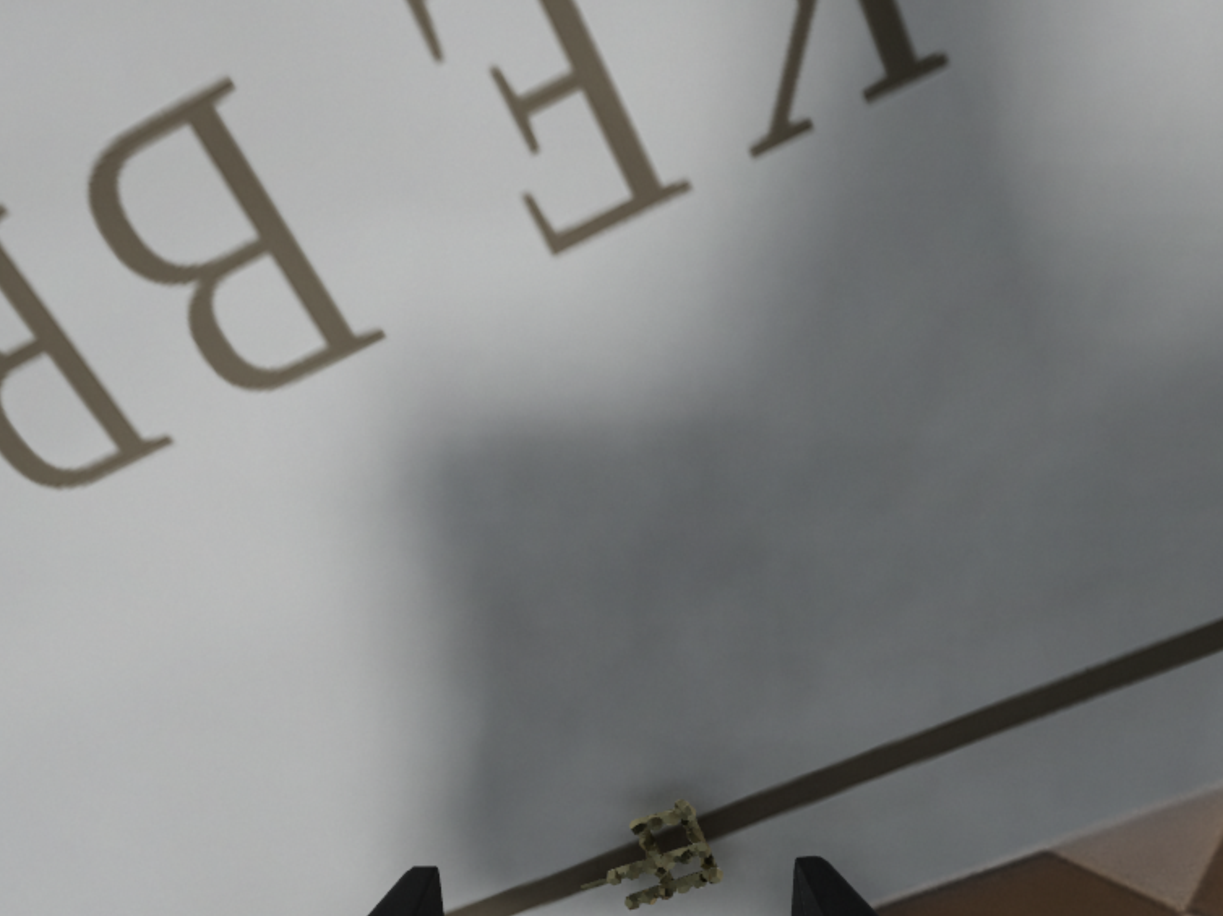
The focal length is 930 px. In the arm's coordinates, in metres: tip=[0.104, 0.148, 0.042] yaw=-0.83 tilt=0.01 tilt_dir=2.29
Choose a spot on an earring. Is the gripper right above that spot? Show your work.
Earring: pixel (662, 868)
Where the gripper would land: (617, 797)
Error right in the image: about 0.006 m
Error up in the image: about -0.010 m
Image right, in the arm's axes = (cos(yaw), sin(yaw)) = (cos(-0.83), sin(-0.83)) = (0.675, -0.738)
Image up, in the arm's axes = (-sin(yaw), cos(yaw)) = (0.738, 0.675)
Move = error right * image right + error up * image up = 0.006 * (0.675, -0.738) + (-0.010) * (0.738, 0.675) = (-0.003, -0.011) m
New position = tip + move = (0.104, 0.148) + (-0.003, -0.011) = (0.101, 0.137) m
Distance to move = sqrt((-0.003)^2 + (-0.011)^2) = 0.011 m
Lined up (within 0.02 m)? 0.011 < 0.02, so yes
